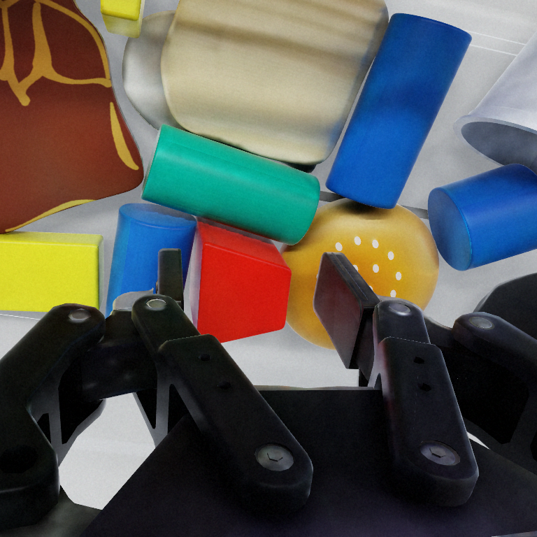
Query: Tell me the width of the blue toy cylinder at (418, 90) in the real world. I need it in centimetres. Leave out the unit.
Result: 2.7
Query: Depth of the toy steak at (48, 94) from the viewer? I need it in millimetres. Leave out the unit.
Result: 177
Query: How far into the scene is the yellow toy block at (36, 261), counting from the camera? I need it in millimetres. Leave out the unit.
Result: 193
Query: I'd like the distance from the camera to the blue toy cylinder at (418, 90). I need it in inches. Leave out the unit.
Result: 6.5
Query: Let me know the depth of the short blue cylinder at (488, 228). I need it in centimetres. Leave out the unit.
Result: 18.2
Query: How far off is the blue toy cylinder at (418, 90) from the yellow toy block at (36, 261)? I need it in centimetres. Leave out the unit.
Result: 14.7
